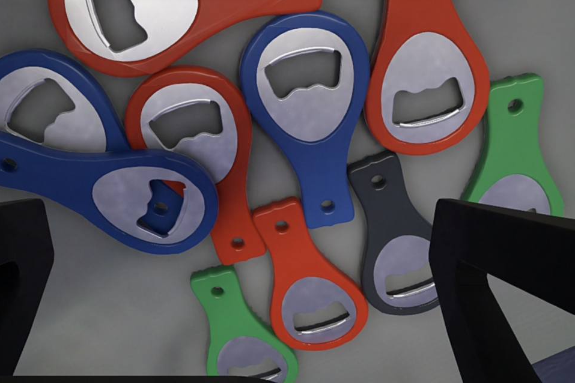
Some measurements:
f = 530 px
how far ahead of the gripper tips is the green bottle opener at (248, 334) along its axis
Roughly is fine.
12 centimeters
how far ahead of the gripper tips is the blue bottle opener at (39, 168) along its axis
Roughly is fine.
10 centimeters
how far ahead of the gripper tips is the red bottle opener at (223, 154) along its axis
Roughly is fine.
11 centimeters
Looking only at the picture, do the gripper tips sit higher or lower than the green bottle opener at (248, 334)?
higher
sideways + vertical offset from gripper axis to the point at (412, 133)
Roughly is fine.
right: 6 centimeters, down: 2 centimeters
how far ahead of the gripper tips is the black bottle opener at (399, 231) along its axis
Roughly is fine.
11 centimeters
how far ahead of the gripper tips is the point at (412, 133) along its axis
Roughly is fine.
11 centimeters
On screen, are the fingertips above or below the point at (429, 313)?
above
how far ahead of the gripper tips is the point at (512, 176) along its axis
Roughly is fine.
11 centimeters
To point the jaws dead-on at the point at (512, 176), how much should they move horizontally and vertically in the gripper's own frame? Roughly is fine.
right: 11 centimeters, down: 4 centimeters
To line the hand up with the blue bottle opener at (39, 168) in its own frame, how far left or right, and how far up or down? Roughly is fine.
left: 8 centimeters, down: 3 centimeters
